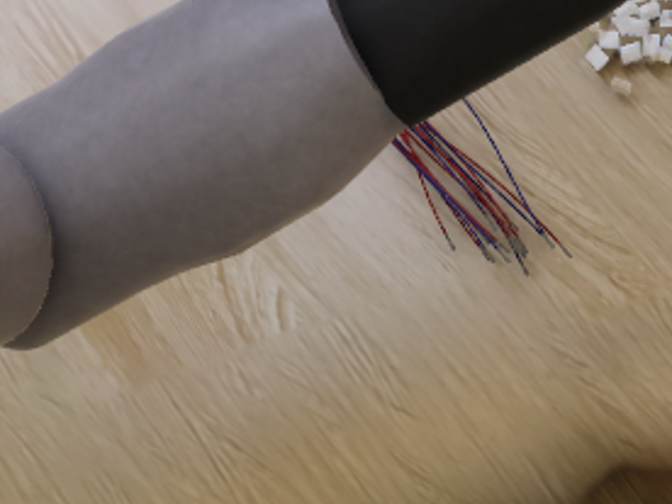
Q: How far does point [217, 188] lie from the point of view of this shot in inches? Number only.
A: 32.4
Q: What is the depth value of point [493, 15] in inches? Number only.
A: 31.3
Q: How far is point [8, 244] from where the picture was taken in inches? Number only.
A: 32.1
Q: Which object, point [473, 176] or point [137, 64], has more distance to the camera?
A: point [473, 176]
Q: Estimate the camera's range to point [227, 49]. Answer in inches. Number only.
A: 32.0
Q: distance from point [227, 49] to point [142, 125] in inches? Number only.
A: 1.7
